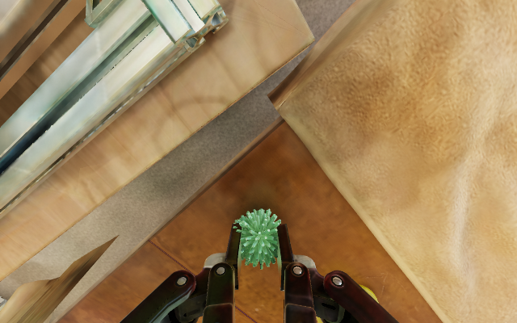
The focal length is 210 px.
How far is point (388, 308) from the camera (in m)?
0.204
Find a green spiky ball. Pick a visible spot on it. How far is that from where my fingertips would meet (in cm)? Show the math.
Where the fingertips would meet: at (258, 234), depth ≈ 15.5 cm
Green spiky ball: at (261, 242), depth ≈ 13.5 cm
Forward = object depth - fingertip depth = 13.5 - 15.5 = -2.0 cm
Right of the fingertips ≈ 0.2 cm
Down from the fingertips ≈ -0.1 cm
Distance = √(forward² + right² + down²) = √((-2.0)² + 0.2² + (-0.1)²) = 2.0 cm
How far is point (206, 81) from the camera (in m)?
0.179
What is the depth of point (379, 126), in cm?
13.7
